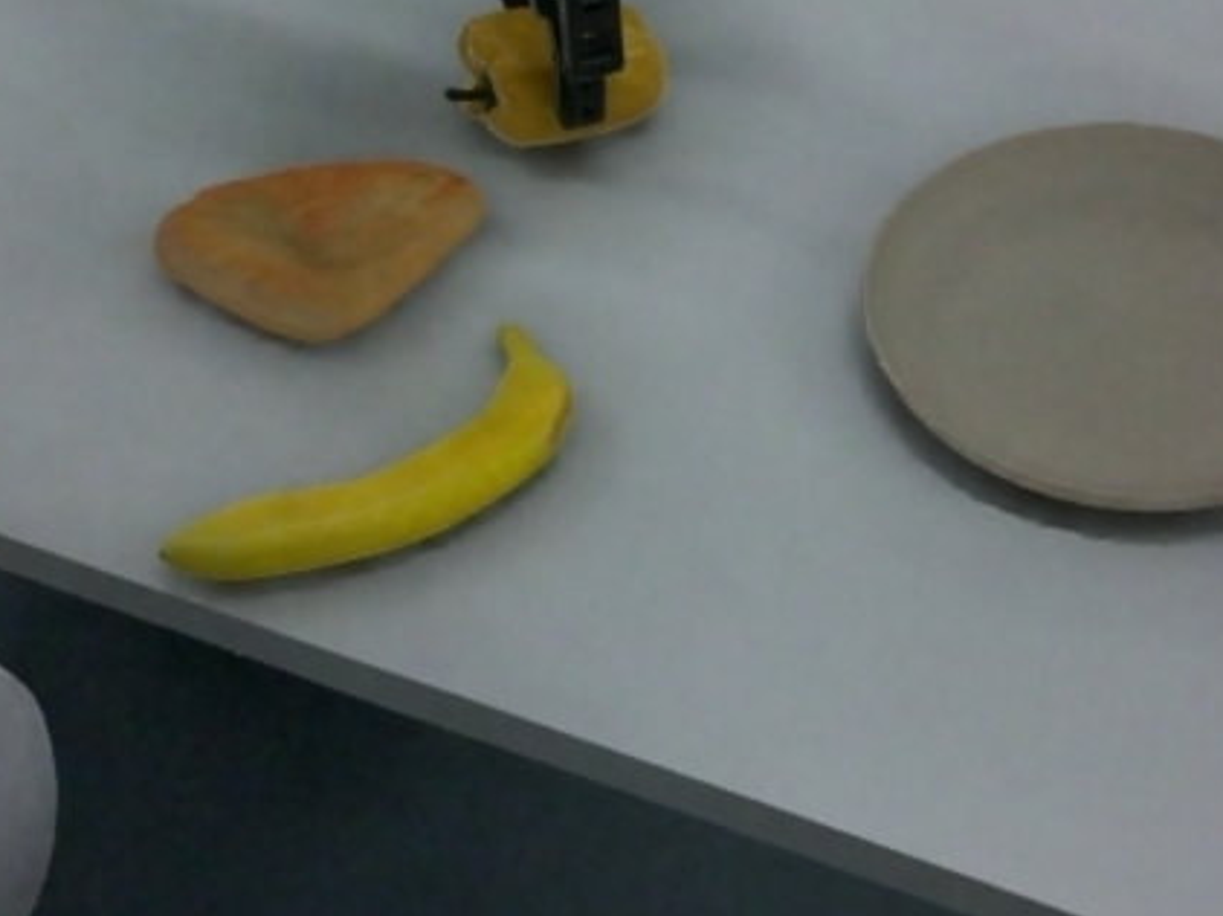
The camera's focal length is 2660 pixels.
What is the depth value of the golden-brown bread located at (299,244)? Give it in mm. Answer: 1160 mm or so.
What is the true length of the golden-brown bread located at (299,244), not its size in pixels? Give it in mm. Answer: 134 mm end to end.
What is the depth value of the yellow banana located at (497,433)? Give it in mm. Answer: I'd estimate 1077 mm.
Let me know the depth of the plate located at (1192,271). Give it in mm. Answer: Estimated at 1146 mm.
